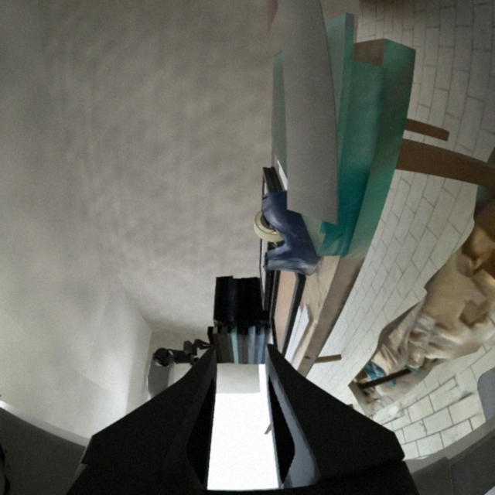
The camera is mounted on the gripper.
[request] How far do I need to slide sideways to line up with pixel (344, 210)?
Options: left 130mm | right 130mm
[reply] right 130mm
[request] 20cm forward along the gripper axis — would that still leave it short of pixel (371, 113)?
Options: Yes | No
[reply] No
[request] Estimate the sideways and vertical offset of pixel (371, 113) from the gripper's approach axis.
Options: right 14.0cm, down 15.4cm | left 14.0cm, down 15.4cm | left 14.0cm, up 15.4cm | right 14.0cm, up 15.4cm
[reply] right 14.0cm, up 15.4cm
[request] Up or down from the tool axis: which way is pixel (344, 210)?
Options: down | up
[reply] up
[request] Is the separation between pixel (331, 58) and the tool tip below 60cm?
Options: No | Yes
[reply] Yes
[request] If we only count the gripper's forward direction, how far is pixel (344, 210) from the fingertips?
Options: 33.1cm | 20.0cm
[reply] 20.0cm
